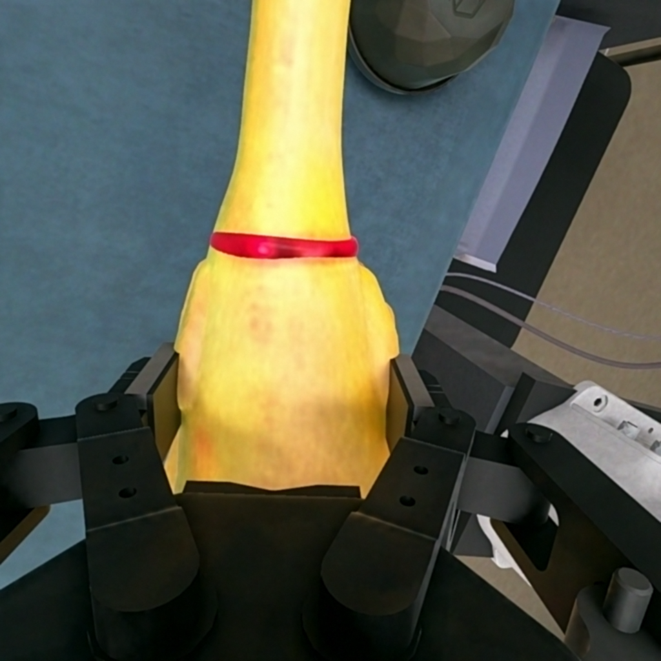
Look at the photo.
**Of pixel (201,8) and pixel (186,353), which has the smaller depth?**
Pixel (186,353).

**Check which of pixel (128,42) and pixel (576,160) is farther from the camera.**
Pixel (576,160).

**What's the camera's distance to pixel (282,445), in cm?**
Around 12.9 centimeters.

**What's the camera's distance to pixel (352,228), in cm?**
Around 31.8 centimeters.

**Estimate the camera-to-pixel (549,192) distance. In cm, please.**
Around 100.5 centimeters.

